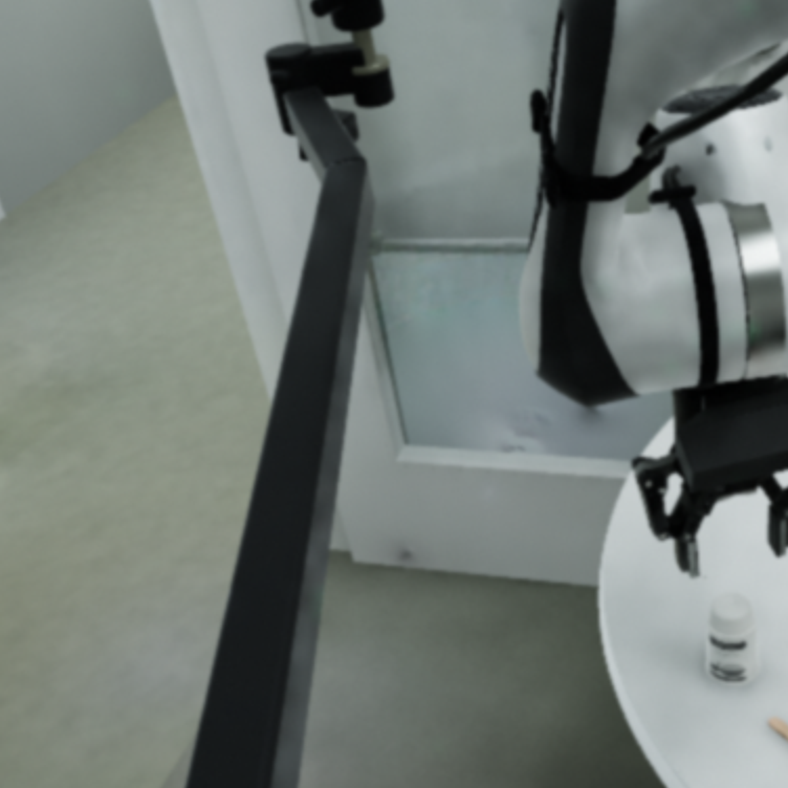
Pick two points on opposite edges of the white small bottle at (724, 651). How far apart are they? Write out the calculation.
Physical size ≈ 4.0 cm
Edges: (706, 651), (758, 651)
Size in pixels = 758 - 706 = 52 px
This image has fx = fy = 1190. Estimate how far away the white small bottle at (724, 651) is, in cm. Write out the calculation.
Depth = focal length * physical size / size in pixels = 1190 * 4.0 / 52 = 91.5 cm
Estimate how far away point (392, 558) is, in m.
2.182
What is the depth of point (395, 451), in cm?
202.4
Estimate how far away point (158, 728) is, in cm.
194.7
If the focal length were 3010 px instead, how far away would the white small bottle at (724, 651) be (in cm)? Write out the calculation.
Depth = focal length * physical size / size in pixels = 3010 * 4.0 / 52 = 231.5 cm
